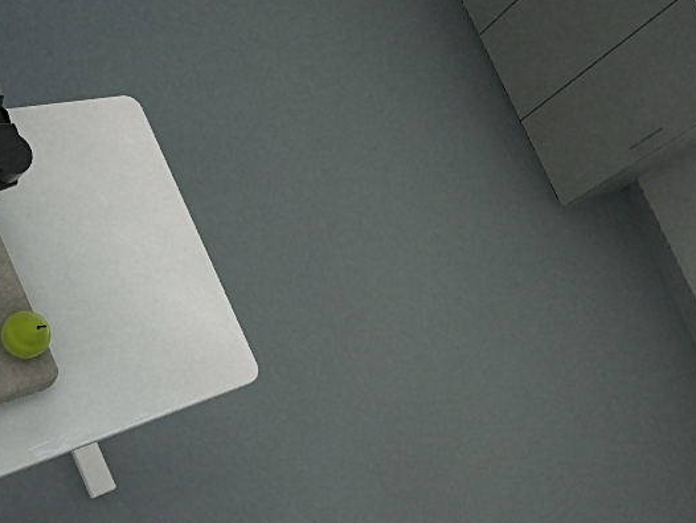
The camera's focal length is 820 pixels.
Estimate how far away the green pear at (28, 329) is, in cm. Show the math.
Actual span ≈ 7.1 cm
Edges: (12, 354), (38, 315)
Apparent span = √((38 - 12)² + (354 - 315)²) = 47 px
Depth = focal length × actual span / apparent span = 820 × 7.1 / 47 = 123.9 cm
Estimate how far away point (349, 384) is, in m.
2.59
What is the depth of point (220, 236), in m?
2.50
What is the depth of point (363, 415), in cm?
258.4
